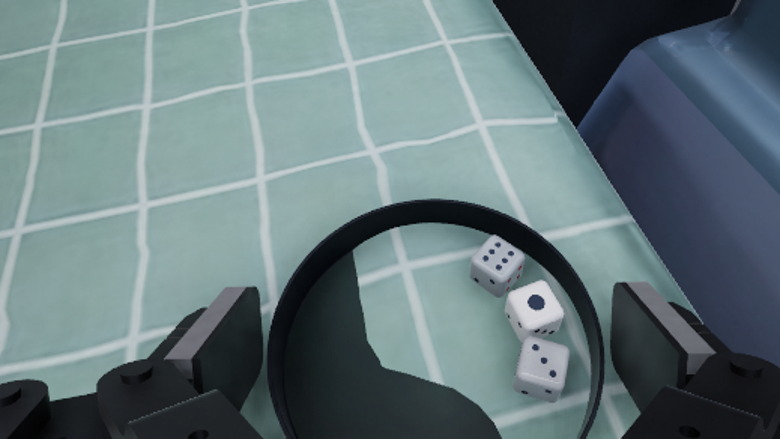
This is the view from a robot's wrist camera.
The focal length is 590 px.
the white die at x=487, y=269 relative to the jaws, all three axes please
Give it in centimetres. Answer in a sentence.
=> My fingers reach the white die at x=487, y=269 once I move 1.4cm right, 0.7cm up and 1.1cm forward.
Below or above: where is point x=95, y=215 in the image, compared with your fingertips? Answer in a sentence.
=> Point x=95, y=215 appears above the fingertips in the image.
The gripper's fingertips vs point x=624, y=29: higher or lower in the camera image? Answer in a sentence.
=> The gripper's fingertips are lower in the camera image.
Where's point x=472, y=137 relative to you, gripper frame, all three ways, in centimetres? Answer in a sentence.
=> From the current fingertip position, point x=472, y=137 is reached by moving 1.3cm right, 3.5cm up and 6.2cm forward.
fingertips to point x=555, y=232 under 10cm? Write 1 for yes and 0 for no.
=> 1
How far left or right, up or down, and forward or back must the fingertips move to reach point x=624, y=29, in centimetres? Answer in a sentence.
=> To touch point x=624, y=29, the robot must shift its gripper 13.7cm right, 8.0cm up and 28.9cm forward.
